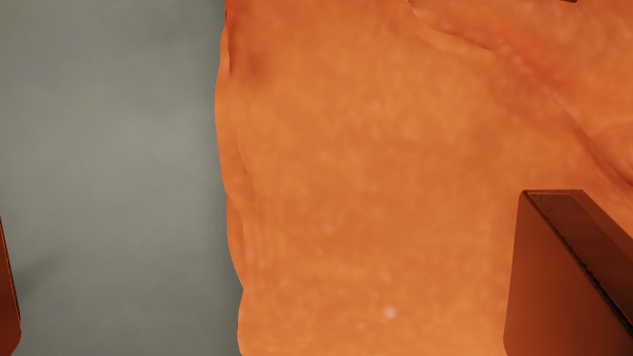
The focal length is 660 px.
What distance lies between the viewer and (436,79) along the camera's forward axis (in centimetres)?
10.7

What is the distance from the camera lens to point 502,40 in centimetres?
10.6

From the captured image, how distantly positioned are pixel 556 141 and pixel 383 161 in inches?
1.27

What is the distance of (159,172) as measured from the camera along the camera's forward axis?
0.142 m

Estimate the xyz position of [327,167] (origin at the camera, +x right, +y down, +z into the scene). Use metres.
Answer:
(0.002, -0.002, 0.106)

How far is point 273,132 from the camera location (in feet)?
0.345

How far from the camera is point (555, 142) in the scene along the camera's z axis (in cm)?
11.5

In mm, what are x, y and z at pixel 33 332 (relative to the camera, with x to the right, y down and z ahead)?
(-67, 37, 157)

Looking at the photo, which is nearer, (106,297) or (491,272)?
(491,272)

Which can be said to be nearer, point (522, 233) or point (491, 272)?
point (522, 233)

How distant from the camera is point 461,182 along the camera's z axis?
0.109 metres

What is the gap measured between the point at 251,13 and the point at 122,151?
0.177 ft

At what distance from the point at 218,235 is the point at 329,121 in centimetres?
5.3

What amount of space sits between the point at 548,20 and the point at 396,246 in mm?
43

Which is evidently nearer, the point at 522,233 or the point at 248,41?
the point at 522,233

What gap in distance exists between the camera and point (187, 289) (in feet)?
0.499

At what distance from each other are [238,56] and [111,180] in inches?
2.13

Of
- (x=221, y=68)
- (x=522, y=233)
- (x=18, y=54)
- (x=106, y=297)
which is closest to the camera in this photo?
(x=522, y=233)

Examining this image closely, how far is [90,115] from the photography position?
137mm

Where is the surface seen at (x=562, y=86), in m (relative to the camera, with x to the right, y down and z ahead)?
(0.043, -0.016, 0.113)

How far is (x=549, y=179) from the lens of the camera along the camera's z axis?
11.2 cm

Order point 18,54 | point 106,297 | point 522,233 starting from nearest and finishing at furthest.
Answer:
point 522,233 → point 18,54 → point 106,297

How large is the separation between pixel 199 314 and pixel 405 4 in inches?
3.56
